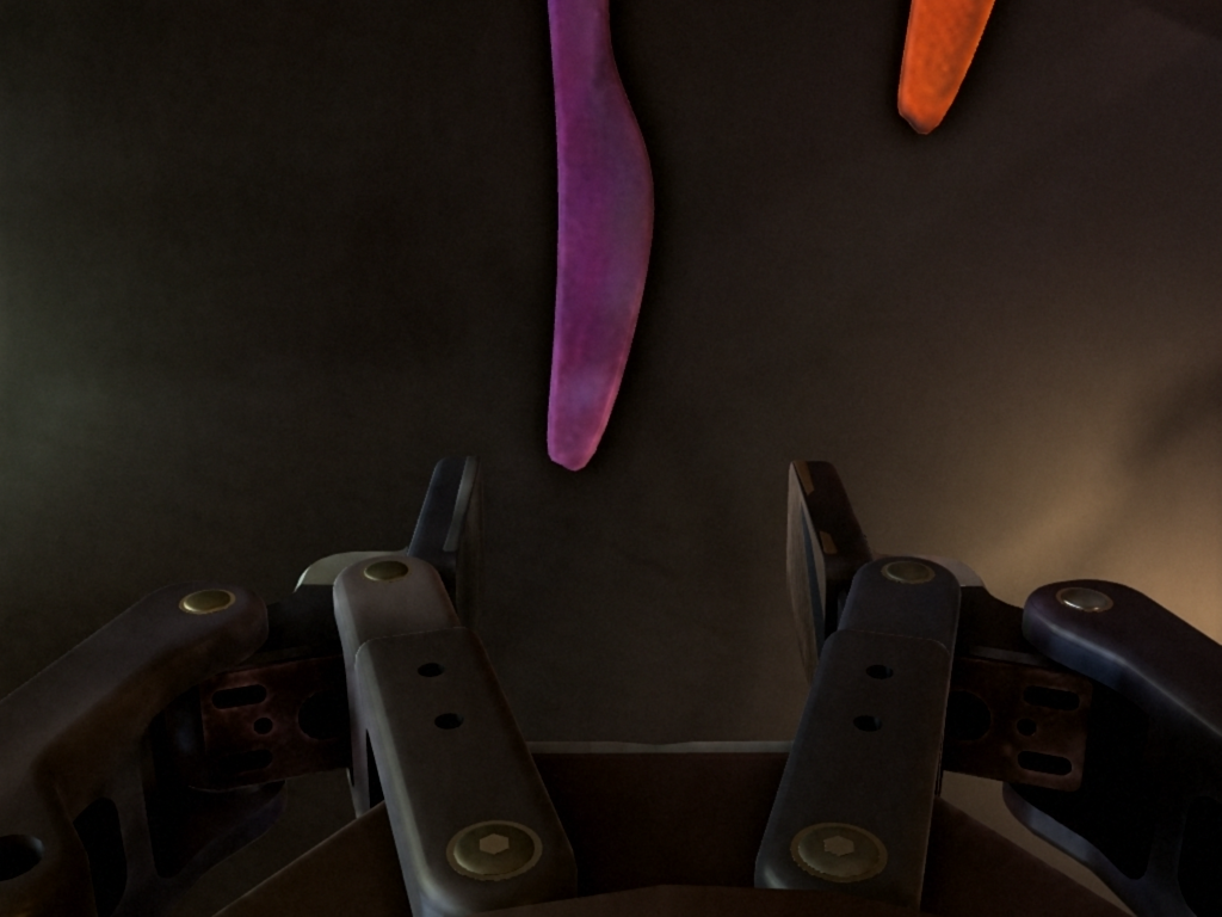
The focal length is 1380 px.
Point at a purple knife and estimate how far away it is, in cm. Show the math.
Pixel: (581, 391)
Opposite edges: (558, 235), (652, 235)
Apparent size = 652 - 558 = 94 px
Physical size ≈ 2.0 cm
Depth = focal length · physical size / apparent size = 1380 · 2.0 / 94 = 29.4 cm
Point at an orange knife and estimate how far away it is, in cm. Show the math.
Pixel: (926, 51)
Opposite edges: (904, 47), (966, 70)
Apparent size = √((966 - 904)² + (70 - 47)²) = 66 px
Physical size ≈ 1.4 cm
Depth = focal length · physical size / apparent size = 1380 · 1.4 / 66 = 29.3 cm
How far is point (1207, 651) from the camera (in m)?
0.14
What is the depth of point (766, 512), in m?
0.30
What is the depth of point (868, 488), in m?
0.30
